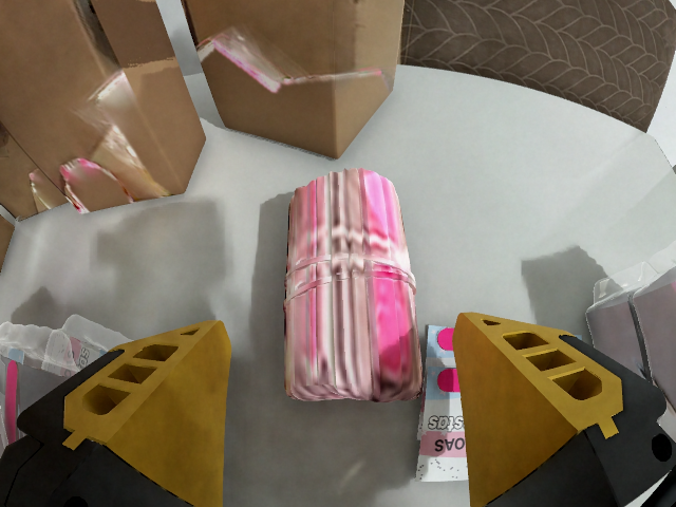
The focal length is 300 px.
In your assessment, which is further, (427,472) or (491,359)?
(427,472)

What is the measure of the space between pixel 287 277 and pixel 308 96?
89mm

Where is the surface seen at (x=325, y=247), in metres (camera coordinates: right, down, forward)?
(-0.004, -0.002, 0.092)

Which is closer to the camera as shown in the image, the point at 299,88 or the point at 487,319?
the point at 487,319

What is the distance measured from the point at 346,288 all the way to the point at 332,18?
10.0 centimetres

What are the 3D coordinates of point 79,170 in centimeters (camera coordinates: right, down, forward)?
(-15.3, -4.9, 12.5)

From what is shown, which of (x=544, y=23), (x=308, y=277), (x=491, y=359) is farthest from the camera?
(x=544, y=23)

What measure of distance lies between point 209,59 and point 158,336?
5.64 inches

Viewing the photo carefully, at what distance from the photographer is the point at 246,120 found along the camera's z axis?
0.17 meters

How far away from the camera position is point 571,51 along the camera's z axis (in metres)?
0.19

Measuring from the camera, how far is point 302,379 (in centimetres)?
7.9

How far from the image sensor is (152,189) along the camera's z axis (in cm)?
15.1

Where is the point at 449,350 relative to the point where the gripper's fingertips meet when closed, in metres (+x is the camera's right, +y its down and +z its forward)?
(0.046, 0.017, 0.023)

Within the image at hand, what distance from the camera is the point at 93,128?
10.3 cm

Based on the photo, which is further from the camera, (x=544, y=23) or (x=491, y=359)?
(x=544, y=23)

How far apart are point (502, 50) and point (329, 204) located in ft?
0.86

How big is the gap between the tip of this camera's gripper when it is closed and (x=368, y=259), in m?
0.02

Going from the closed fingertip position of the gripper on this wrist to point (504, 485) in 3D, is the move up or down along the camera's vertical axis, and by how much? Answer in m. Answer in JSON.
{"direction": "down", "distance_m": 0.030}

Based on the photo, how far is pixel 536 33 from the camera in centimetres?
18.5

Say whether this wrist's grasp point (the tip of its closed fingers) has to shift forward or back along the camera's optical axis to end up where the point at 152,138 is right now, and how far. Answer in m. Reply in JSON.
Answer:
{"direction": "forward", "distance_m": 0.027}

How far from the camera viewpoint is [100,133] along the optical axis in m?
0.11

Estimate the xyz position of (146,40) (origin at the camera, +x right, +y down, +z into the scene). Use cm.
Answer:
(-9.0, -10.0, 9.4)

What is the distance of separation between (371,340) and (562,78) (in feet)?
1.10

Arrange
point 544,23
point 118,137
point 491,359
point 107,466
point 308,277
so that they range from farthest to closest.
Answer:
point 544,23, point 118,137, point 308,277, point 491,359, point 107,466

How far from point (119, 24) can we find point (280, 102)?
0.302 feet

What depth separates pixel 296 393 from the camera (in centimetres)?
8.0

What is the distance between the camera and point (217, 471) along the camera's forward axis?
0.07 meters
